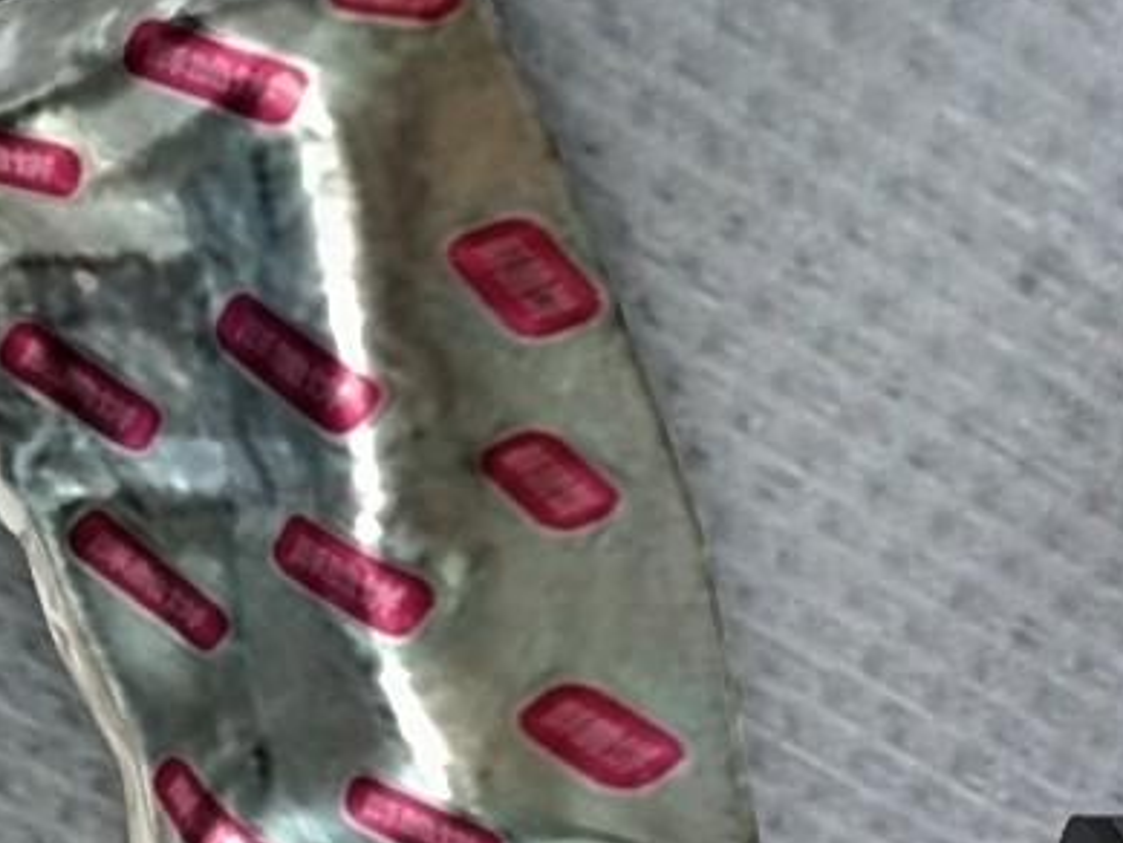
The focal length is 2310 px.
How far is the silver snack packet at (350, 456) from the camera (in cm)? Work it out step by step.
Actual size ≈ 8.6 cm
Edge pixels: (35, 582), (634, 344)
Size in pixels = sqrt((634 - 35)^2 + (582 - 344)^2) = 645 px
Depth = focal length * actual size / size in pixels = 2310 * 8.6 / 645 = 30.8 cm
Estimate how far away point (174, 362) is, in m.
0.293
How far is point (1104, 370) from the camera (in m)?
0.324
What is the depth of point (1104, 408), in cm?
32.6
